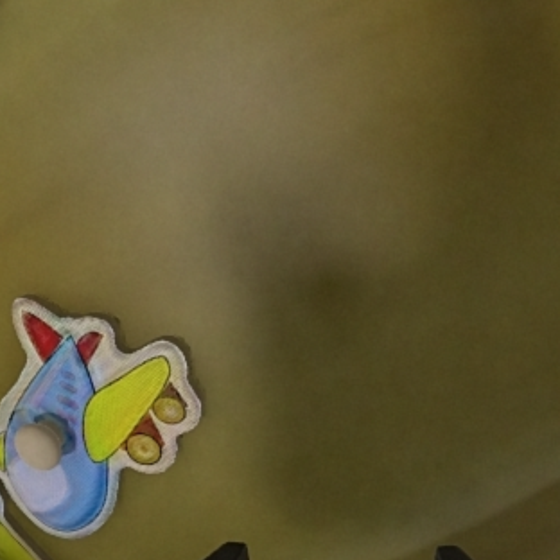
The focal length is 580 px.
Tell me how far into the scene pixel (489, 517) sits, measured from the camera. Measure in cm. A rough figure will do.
13 cm or so.

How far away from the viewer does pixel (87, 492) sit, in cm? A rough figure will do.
Roughly 14 cm from the viewpoint.

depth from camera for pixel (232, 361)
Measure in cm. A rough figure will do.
It's about 12 cm away.

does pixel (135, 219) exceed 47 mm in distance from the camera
yep

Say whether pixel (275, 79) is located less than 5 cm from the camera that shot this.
nope

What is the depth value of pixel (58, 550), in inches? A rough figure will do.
It's roughly 6 in from the lens.

